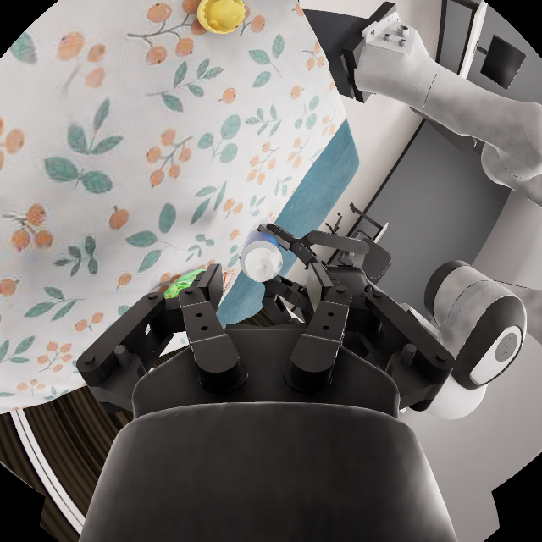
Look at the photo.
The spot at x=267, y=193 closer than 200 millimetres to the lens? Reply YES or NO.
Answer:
NO
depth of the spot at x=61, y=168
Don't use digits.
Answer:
one hundred thirty-two millimetres
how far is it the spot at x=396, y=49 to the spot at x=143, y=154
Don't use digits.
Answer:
four hundred thirty-six millimetres
